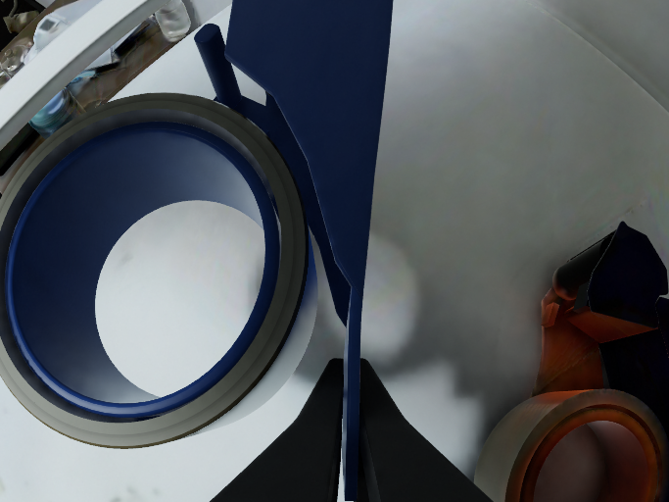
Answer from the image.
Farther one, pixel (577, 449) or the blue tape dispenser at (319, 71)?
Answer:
pixel (577, 449)
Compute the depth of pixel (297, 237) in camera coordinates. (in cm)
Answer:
9.7 centimetres
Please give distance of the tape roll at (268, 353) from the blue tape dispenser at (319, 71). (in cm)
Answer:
6.1 centimetres
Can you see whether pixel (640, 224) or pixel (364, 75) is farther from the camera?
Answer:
pixel (640, 224)
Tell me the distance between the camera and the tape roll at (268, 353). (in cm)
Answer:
9.0 centimetres
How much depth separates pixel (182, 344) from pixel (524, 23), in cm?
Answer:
6.9 centimetres
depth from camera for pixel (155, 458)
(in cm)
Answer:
20.3 centimetres
